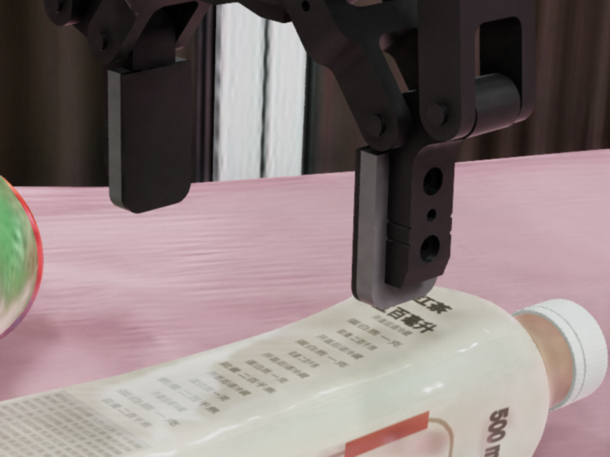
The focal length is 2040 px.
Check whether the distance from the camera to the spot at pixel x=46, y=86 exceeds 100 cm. no
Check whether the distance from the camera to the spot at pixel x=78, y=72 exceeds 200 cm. no
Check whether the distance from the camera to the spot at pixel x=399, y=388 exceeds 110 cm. no
